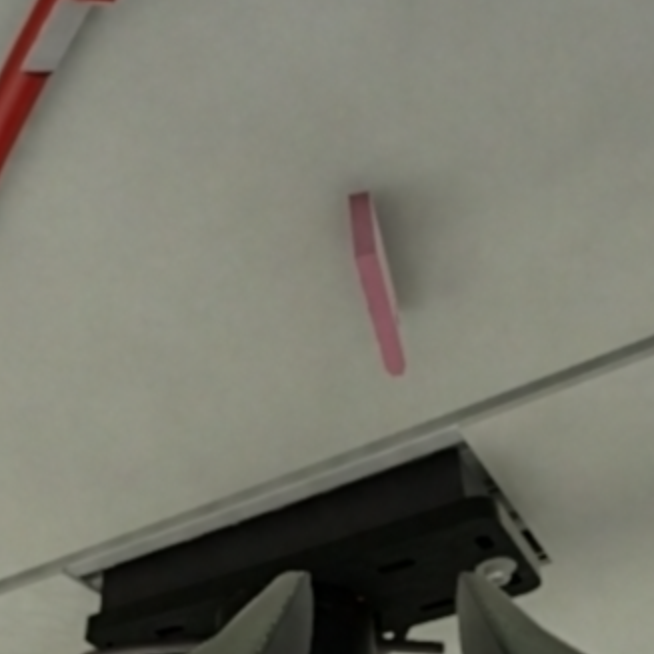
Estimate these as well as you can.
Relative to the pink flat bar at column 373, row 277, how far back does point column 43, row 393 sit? Approximately 6.7 centimeters.
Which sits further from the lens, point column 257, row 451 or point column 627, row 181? The farther one is point column 257, row 451.
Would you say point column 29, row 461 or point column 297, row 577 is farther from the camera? The more distant is point column 29, row 461.
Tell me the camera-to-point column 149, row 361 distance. I'd say 25.8 centimeters.
